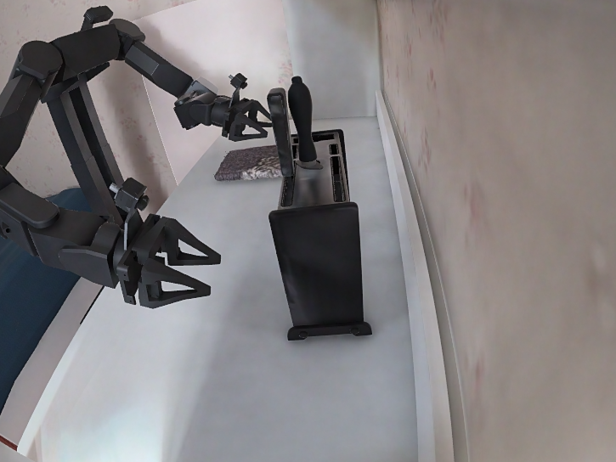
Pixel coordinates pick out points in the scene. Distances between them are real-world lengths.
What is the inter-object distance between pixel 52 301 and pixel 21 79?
109.2 cm

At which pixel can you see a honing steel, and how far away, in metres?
(299, 94), 0.337 metres

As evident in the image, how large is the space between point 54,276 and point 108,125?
29.02 inches

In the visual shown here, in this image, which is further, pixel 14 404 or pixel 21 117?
pixel 14 404

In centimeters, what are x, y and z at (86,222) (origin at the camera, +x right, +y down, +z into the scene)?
(-27.4, -0.9, 35.7)

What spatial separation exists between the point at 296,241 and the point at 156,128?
124.6 cm

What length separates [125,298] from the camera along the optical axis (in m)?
0.35

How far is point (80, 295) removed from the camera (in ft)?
4.61

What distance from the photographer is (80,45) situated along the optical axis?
0.66 meters

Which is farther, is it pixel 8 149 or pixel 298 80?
pixel 8 149

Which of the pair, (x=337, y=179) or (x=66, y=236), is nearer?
(x=66, y=236)

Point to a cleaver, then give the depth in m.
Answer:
(281, 119), 0.342 m

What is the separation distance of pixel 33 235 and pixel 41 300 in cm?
118.7

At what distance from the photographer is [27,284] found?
106.5 centimetres

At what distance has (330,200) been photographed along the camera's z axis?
13.17 inches

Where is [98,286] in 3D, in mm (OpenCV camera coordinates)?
(-1111, 299, 1548)

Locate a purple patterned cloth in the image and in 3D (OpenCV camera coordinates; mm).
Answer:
[263,162], at (-114, -176, 855)

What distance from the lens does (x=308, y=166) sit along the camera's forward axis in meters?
0.39

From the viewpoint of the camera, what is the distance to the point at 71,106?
0.80 m

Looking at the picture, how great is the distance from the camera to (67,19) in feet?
3.26
